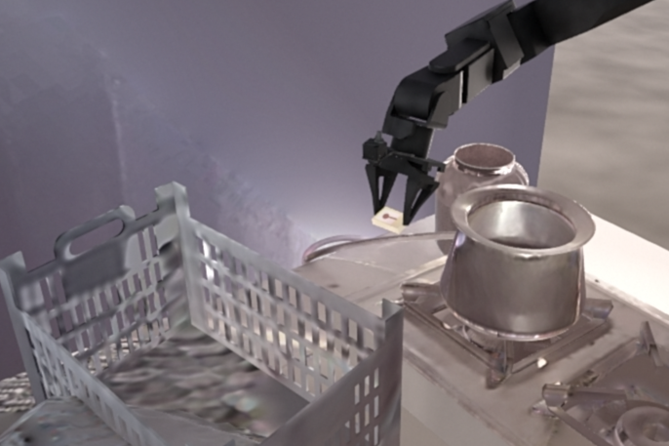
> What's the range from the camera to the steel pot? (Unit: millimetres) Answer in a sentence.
Its depth is about 787 mm.
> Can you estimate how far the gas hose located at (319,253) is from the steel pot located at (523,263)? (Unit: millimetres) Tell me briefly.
About 545 mm.
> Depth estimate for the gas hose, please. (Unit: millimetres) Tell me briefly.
Looks like 1252 mm.
